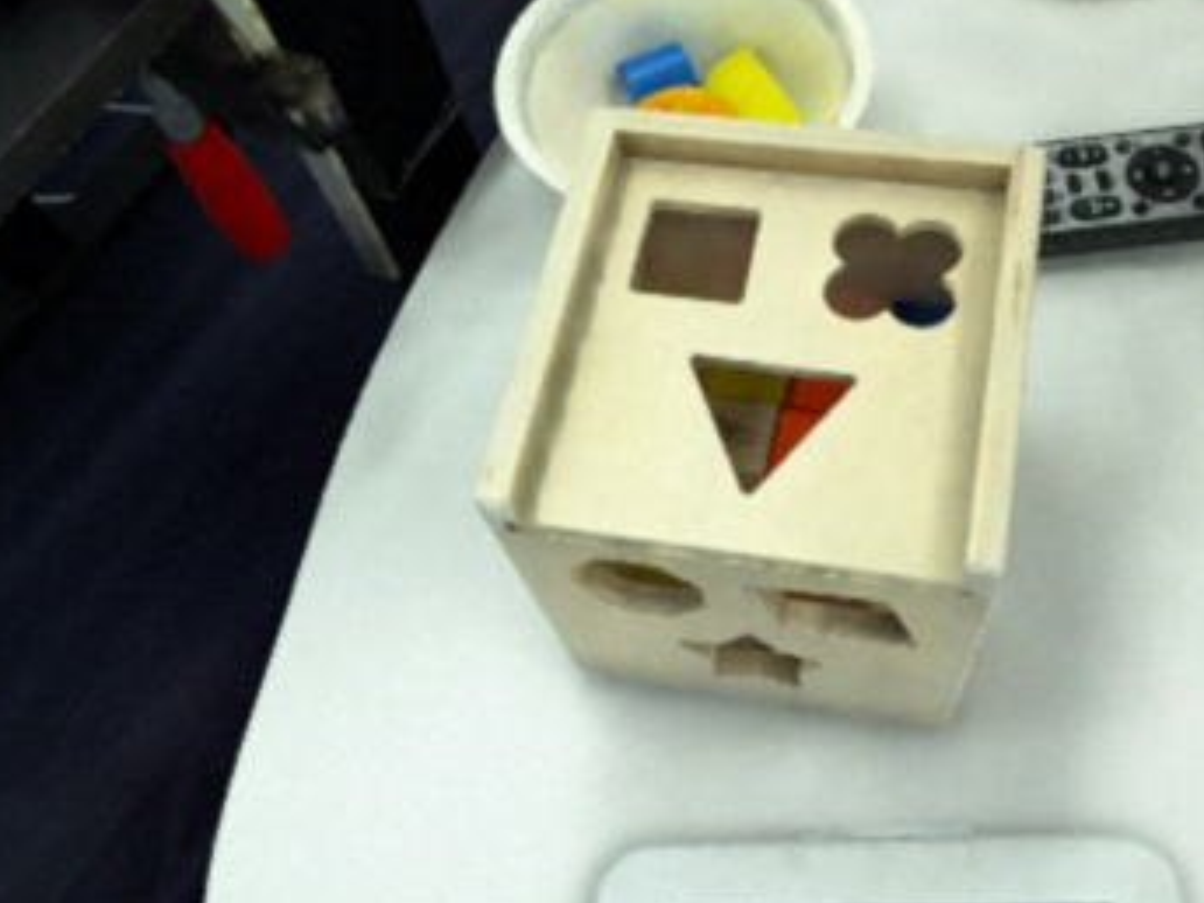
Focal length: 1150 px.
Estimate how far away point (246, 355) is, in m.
1.426
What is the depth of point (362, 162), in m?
0.464
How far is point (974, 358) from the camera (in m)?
0.327
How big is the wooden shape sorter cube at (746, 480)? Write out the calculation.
Actual size ≈ 19.1 cm
Edge pixels: (716, 692), (797, 122)
Size in the image = √((797 - 716)² + (692 - 122)²) = 576 px
